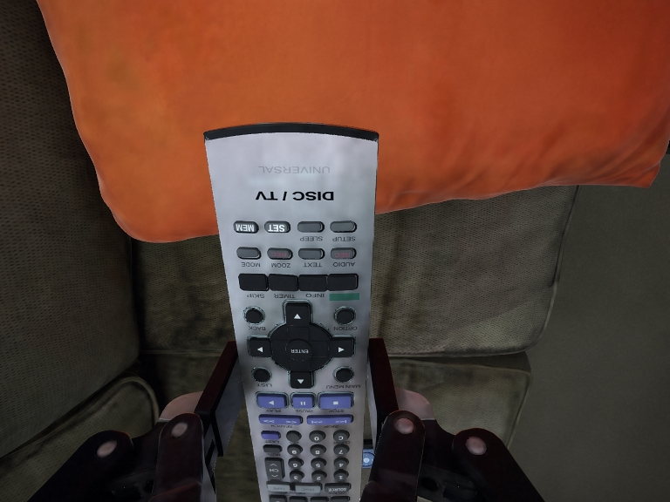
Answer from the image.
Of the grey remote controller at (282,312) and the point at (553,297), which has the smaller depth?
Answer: I'd say the grey remote controller at (282,312).
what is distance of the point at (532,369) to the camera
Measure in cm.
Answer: Estimated at 110.3 cm.
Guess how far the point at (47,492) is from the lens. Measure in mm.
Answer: I'd estimate 84 mm.
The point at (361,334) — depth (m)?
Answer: The camera is 0.124 m from the point at (361,334).
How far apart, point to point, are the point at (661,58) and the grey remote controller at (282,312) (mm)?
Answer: Looks like 254 mm.
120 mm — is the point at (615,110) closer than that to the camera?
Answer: No
